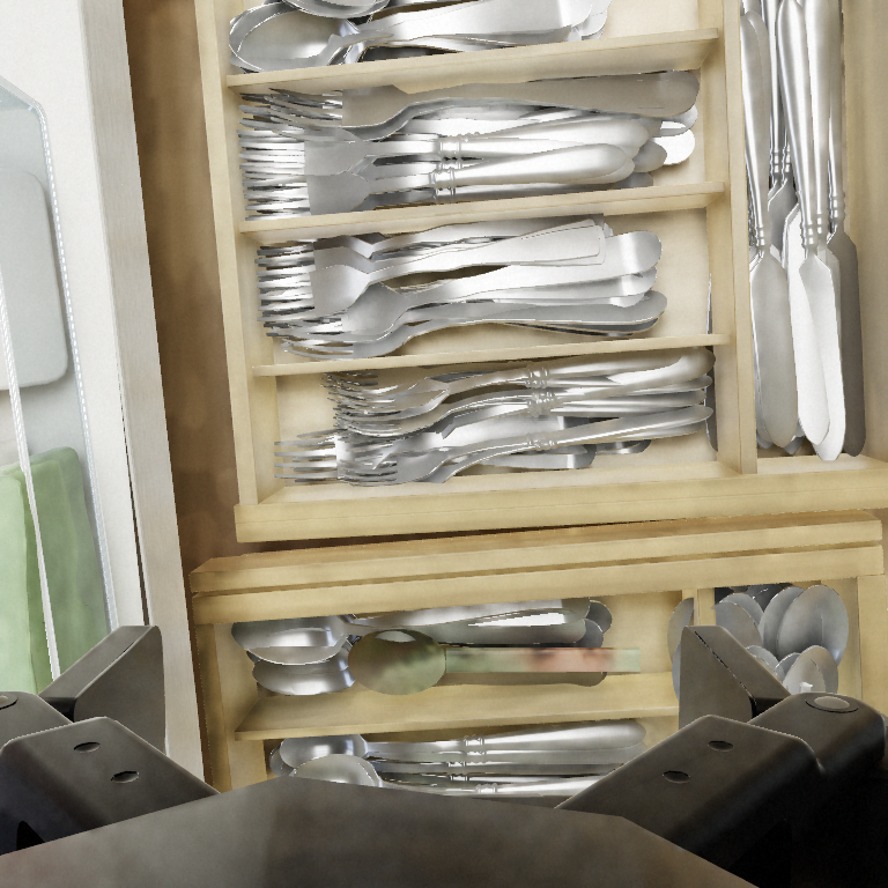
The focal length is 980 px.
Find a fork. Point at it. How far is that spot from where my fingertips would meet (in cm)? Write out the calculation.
Where the fingertips would meet: pixel (422, 657), depth ≈ 17.5 cm
Fork: pixel (607, 279), depth ≈ 48.7 cm
Forward = object depth − fingertip depth = 48.7 − 17.5 = 31.2 cm
Right of the fingertips ≈ 8.5 cm
Down from the fingertips ≈ -12.0 cm
Straight-line distance = √(forward² + right² + down²) = √(31.2² + 8.5² + (-12.0)²) = 34.5 cm
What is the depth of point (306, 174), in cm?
47.2
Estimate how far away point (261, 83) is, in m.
0.454
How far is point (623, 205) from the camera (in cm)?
46.0
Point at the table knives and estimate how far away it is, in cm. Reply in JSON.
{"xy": [809, 43], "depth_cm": 45.2}
